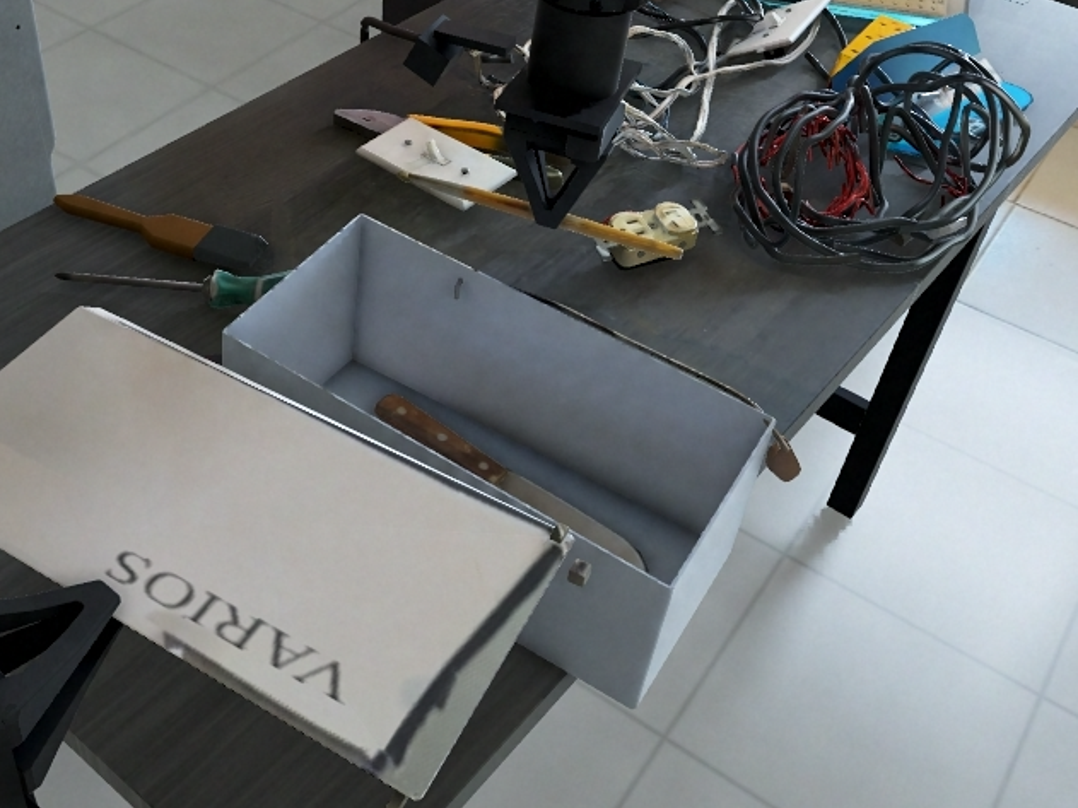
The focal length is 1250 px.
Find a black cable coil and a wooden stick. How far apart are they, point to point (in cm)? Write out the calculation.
Black cable coil: at (860, 91), depth: about 106.7 cm
Wooden stick: at (462, 190), depth: about 84.3 cm
Offset across the image: about 36.5 cm
Depth offset = 106.7 - 84.3 = 22.4 cm
Straight-line distance = sqrt(offset across the image^2 + depth offset^2) = sqrt(36.5^2 + 22.4^2) = 42.8 cm
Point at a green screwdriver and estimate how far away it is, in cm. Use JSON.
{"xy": [214, 292], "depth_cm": 89.5}
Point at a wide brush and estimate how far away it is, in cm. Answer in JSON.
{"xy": [188, 246], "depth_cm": 94.4}
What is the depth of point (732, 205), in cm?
101.1
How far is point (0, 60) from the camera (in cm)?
103.7
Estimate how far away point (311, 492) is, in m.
0.573
